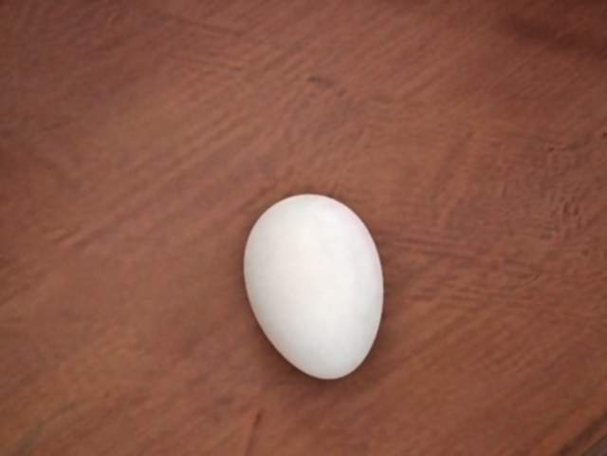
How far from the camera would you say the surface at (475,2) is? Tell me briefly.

Around 0.508 metres.

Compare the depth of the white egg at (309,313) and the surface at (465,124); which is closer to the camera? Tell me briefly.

The closer one is the white egg at (309,313).

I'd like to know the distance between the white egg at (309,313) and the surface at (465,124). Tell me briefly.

Roughly 0.109 metres in a straight line.

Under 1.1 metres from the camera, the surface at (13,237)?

yes

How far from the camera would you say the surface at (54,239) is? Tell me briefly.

It's about 0.464 metres away.

